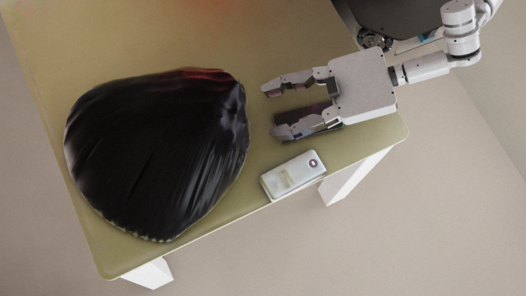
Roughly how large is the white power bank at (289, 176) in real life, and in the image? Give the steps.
Physical span ≈ 15.1 cm
Edge pixels: (264, 190), (320, 160)
Span in pixels = sqrt((320 - 264)^2 + (190 - 160)^2) = 64 px
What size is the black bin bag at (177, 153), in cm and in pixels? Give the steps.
Physical span ≈ 40.5 cm
Edge pixels: (69, 174), (249, 140)
Span in pixels = sqrt((249 - 69)^2 + (174 - 140)^2) = 183 px
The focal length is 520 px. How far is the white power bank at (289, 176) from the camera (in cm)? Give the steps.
Depth = focal length * physical span / span in pixels = 520 * 15.1 / 64 = 122.7 cm
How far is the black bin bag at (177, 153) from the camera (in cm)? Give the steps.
Depth = focal length * physical span / span in pixels = 520 * 40.5 / 183 = 115.1 cm
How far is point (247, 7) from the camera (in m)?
1.375
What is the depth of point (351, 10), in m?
1.964
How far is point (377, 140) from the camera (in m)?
1.275
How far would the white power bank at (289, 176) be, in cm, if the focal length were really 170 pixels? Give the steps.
Depth = focal length * physical span / span in pixels = 170 * 15.1 / 64 = 40.1 cm
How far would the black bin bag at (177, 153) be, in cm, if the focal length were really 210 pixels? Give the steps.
Depth = focal length * physical span / span in pixels = 210 * 40.5 / 183 = 46.5 cm
